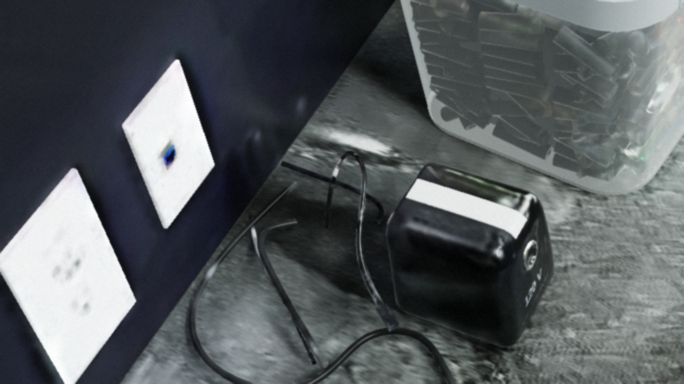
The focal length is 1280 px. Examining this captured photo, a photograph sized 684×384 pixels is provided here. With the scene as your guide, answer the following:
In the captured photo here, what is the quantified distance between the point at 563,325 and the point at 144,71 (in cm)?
35.3

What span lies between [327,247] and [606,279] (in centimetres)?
21.8

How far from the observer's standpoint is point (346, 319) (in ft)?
3.18

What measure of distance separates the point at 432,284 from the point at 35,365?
280mm

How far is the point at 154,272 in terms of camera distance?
0.96 metres

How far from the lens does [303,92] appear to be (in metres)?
1.09

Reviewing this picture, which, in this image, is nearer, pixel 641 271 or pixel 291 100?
pixel 641 271

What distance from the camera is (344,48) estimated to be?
1.13 m

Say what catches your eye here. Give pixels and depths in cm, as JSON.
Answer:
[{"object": "black electric pencil sharpener", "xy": [455, 277], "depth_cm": 89.0}]

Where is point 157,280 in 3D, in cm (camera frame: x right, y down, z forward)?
(-14.0, 6.7, 97.0)

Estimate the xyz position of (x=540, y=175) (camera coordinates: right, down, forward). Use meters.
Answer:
(0.160, -0.013, 1.033)

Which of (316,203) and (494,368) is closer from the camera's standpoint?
(494,368)

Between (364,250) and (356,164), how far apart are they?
0.09m

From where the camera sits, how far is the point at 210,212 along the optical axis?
1010 mm

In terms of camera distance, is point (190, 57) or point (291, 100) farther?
point (291, 100)

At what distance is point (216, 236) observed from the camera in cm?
103.1

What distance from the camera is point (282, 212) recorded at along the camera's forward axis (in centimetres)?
104.8

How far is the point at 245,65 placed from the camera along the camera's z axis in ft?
3.25
